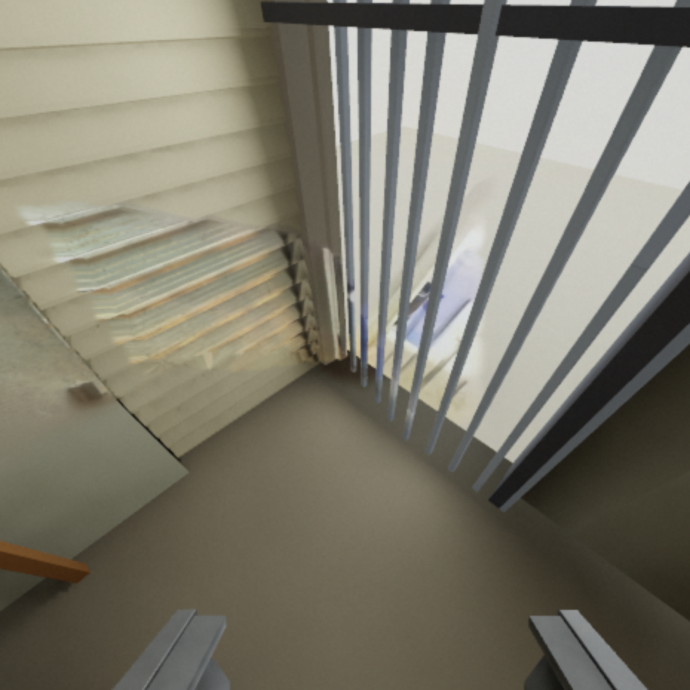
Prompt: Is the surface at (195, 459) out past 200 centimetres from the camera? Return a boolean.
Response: False

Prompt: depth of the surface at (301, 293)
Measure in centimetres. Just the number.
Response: 142.2

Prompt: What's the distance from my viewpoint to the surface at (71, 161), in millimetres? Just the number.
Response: 789

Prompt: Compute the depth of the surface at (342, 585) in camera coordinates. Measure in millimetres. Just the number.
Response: 977

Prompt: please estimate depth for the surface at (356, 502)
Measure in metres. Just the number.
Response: 1.181

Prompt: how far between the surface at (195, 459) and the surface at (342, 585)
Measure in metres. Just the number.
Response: 0.819

